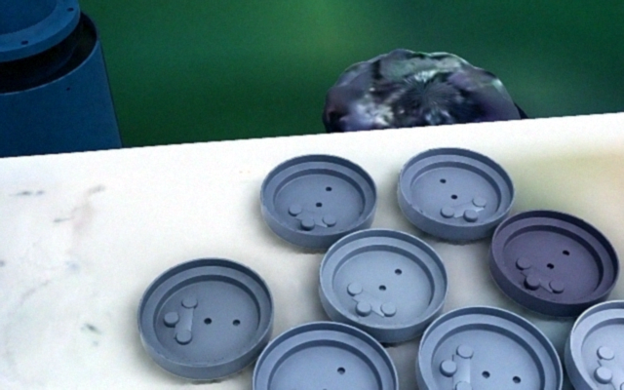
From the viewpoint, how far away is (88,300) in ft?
1.256

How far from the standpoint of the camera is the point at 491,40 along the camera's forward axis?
6.283 feet

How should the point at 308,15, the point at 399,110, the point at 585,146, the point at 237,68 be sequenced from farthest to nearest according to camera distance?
the point at 308,15
the point at 237,68
the point at 399,110
the point at 585,146

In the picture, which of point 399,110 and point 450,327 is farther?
point 399,110

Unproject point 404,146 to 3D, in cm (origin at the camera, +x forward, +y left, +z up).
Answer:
(47.0, -5.6, 2.9)

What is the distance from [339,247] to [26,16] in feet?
1.347

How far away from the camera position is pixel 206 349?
35.8 cm

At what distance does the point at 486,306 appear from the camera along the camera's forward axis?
0.366 metres

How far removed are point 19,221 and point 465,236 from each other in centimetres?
24.2

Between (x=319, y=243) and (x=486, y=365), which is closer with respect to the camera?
(x=486, y=365)

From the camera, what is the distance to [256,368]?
34.0 cm

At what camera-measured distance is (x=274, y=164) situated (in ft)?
1.500

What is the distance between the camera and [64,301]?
382 mm

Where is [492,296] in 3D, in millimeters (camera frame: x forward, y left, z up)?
(389, -91, -51)

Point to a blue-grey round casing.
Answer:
[176,316]

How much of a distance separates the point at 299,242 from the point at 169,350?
0.089 metres

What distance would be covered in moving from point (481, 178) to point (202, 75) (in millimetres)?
1416

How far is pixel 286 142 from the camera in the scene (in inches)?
18.55
